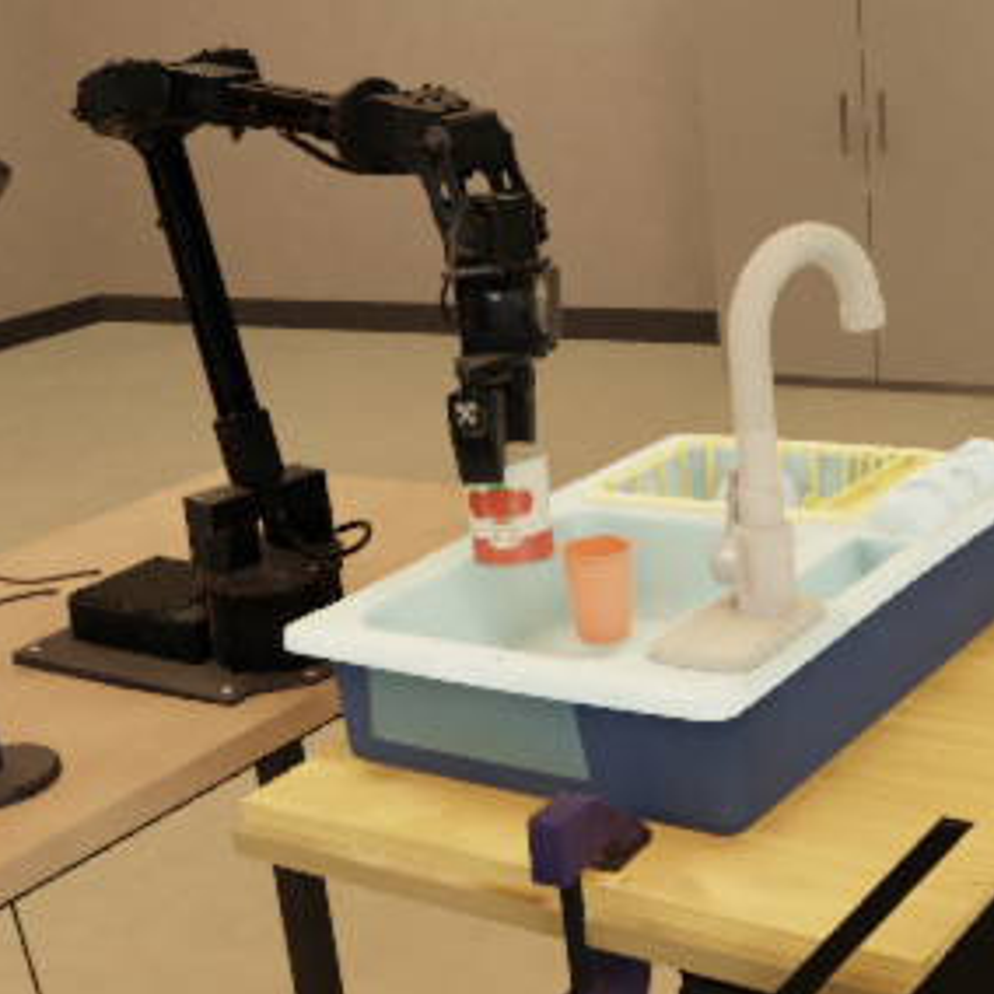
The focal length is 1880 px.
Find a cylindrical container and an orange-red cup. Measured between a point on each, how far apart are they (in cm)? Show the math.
Cylindrical container: at (495, 509), depth ≈ 99.9 cm
Orange-red cup: at (607, 586), depth ≈ 104.6 cm
Offset in the image plane ≈ 7.3 cm
Depth offset = 104.6 − 99.9 = 4.7 cm
Total distance = √(offset in the image plane² + depth offset²) = √(7.3² + 4.7²) = 8.7 cm
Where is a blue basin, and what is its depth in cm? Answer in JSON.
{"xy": [964, 596], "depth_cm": 103.4}
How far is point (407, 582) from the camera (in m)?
1.019
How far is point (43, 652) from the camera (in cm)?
126.6
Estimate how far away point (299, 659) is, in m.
1.197
